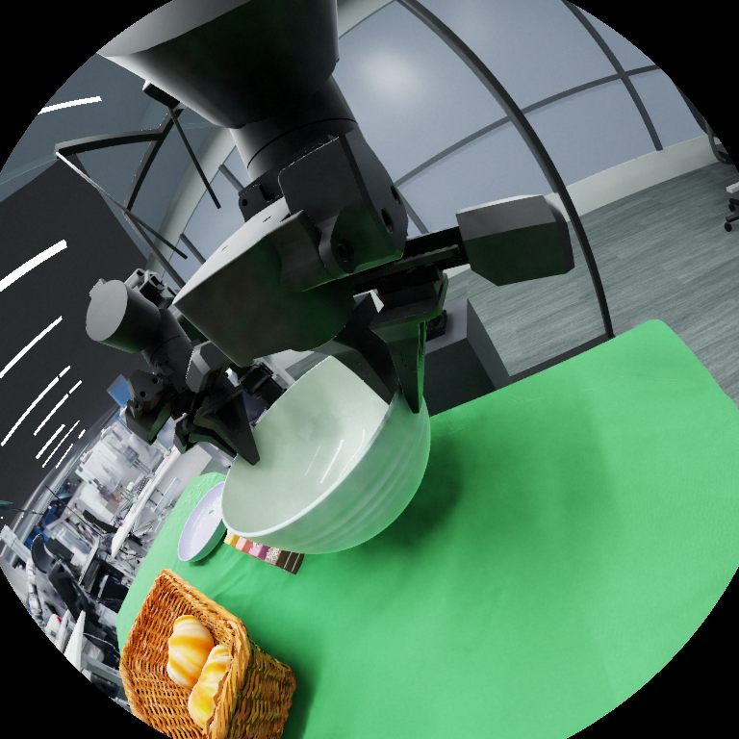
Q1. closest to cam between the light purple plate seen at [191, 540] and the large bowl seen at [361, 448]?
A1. The large bowl

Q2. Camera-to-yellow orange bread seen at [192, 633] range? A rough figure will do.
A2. 0.19 m

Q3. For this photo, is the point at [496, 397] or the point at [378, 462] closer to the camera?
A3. The point at [378, 462]

